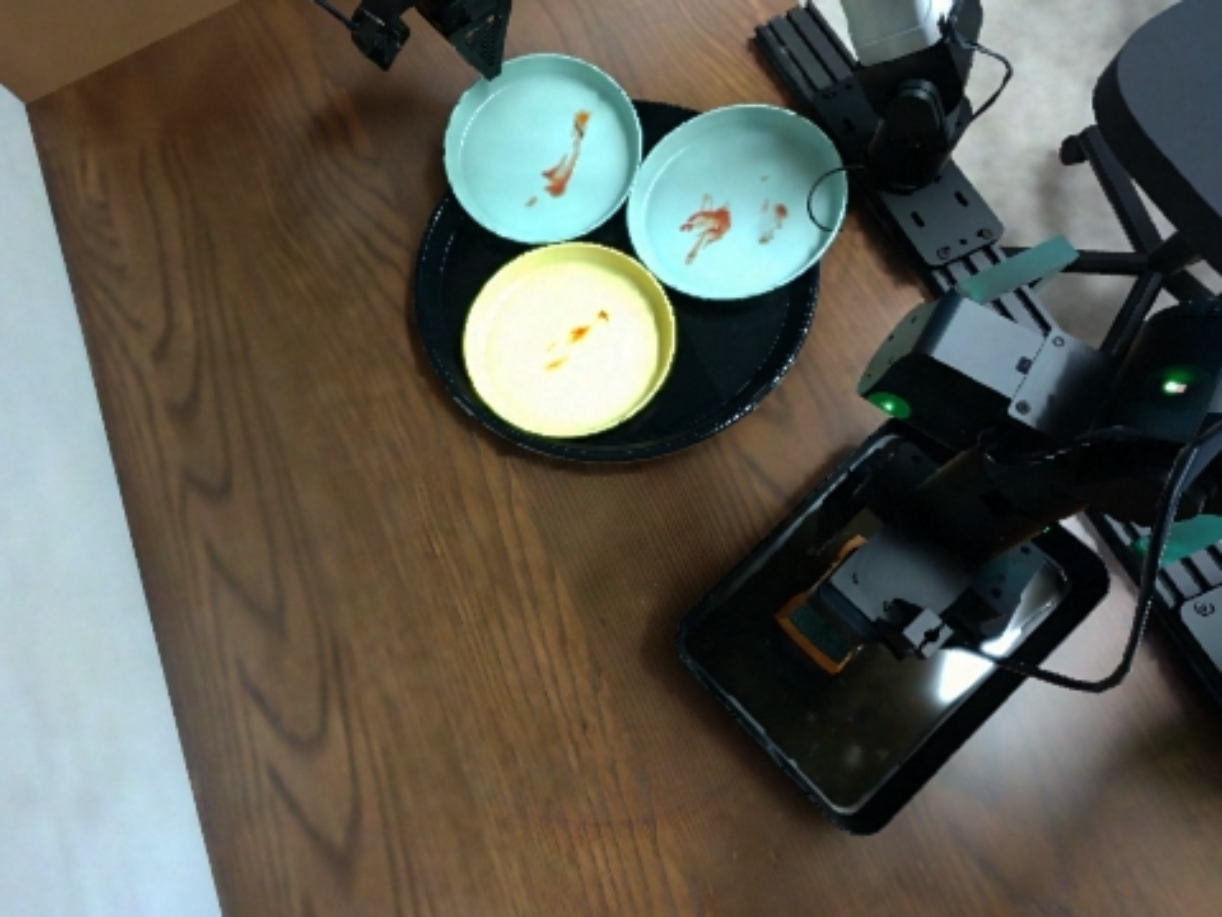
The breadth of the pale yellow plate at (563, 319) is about 7.3 in.
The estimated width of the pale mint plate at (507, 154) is 7.2 in.
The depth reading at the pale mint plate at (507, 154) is 27.0 in.
